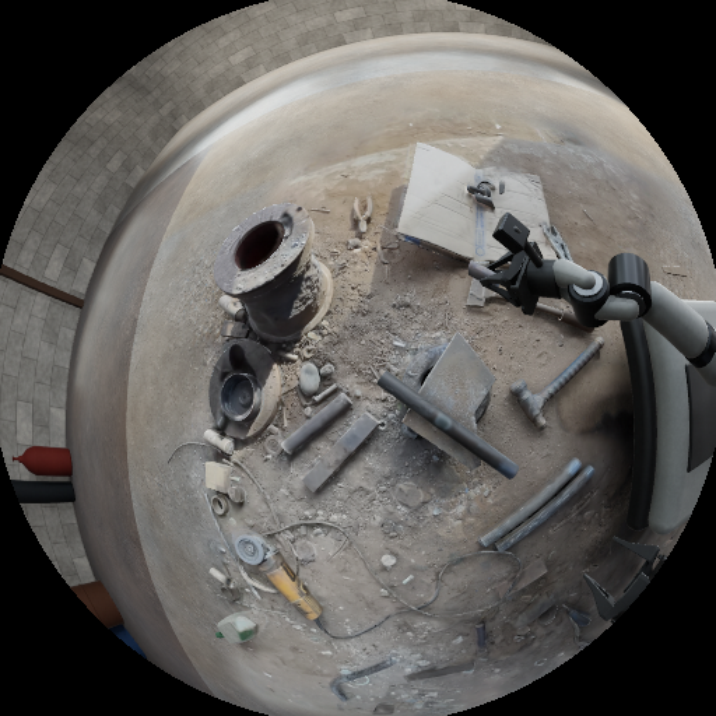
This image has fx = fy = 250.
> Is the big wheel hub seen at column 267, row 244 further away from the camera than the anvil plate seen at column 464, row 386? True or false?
True
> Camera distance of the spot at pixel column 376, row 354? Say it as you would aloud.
Fifty-six centimetres
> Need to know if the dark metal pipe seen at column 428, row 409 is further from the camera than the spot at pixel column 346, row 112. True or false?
False
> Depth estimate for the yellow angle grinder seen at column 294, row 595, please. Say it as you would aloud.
Forty-two centimetres
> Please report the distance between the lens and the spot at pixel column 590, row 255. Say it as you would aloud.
Forty-five centimetres
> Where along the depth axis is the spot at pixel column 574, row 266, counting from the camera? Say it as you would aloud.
Twenty-two centimetres
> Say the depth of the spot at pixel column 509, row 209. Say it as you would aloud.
Fifty-three centimetres
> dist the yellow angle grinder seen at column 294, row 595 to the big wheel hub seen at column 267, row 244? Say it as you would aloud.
Eighty-five centimetres
